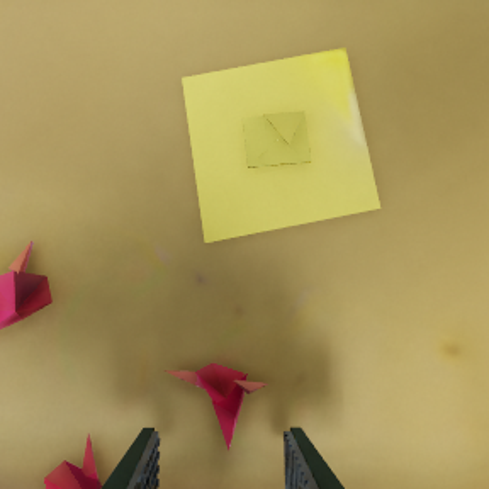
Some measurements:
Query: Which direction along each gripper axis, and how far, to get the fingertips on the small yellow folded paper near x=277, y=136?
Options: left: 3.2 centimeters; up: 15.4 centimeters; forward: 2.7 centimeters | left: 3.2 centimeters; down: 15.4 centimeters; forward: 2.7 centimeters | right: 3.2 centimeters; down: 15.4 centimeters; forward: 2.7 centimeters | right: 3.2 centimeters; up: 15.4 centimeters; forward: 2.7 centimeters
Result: right: 3.2 centimeters; up: 15.4 centimeters; forward: 2.7 centimeters
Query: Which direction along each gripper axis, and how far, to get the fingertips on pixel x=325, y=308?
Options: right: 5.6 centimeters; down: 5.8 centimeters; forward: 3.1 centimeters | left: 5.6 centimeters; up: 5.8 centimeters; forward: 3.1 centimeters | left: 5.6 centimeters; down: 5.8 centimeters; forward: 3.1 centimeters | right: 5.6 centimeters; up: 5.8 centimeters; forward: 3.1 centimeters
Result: right: 5.6 centimeters; up: 5.8 centimeters; forward: 3.1 centimeters
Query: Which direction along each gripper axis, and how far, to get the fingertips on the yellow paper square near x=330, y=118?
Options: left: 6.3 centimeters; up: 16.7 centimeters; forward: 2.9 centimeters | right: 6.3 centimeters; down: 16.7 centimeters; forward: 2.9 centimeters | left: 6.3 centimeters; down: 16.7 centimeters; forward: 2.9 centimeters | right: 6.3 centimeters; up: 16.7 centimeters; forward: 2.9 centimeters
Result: right: 6.3 centimeters; up: 16.7 centimeters; forward: 2.9 centimeters
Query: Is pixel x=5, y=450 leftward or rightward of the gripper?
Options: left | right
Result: left
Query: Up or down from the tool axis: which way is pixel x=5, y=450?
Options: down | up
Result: down
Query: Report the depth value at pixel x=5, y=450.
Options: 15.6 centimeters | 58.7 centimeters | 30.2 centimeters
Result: 15.6 centimeters
